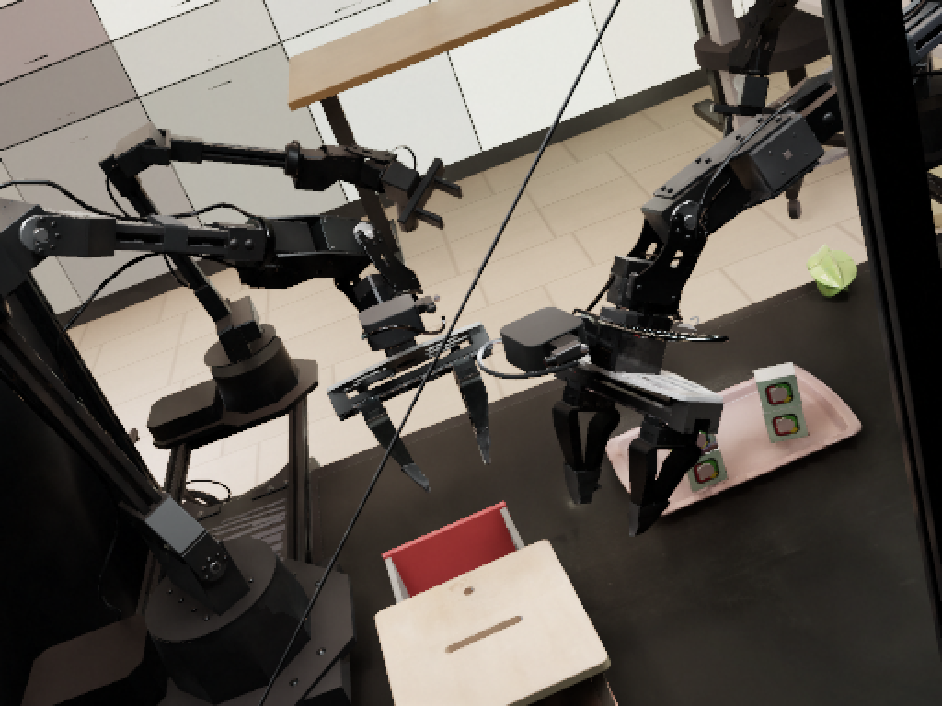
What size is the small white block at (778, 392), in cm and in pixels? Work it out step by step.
Real size ≈ 4.2 cm
Edge pixels: (773, 366), (782, 409)
Size in the image = √((782 - 773)² + (409 - 366)²) = 44 px
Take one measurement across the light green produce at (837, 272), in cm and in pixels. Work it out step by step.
Real size ≈ 4.6 cm
Edge pixels: (819, 289), (850, 261)
Size in the image = √((850 - 819)² + (289 - 261)²) = 42 px
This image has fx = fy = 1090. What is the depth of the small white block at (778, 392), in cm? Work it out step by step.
Distance = focal length × real size / size in the image = 1090 × 4.2 / 44 = 104.0 cm
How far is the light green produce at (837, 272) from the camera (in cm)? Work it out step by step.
Distance = focal length × real size / size in the image = 1090 × 4.6 / 42 = 119.4 cm
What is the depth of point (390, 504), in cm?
117.5
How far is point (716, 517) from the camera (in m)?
0.981
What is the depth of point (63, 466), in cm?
112.9
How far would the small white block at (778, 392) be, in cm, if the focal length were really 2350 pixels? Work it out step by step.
Distance = focal length × real size / size in the image = 2350 × 4.2 / 44 = 224.3 cm
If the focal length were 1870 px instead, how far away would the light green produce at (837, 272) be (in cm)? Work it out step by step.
Distance = focal length × real size / size in the image = 1870 × 4.6 / 42 = 204.8 cm
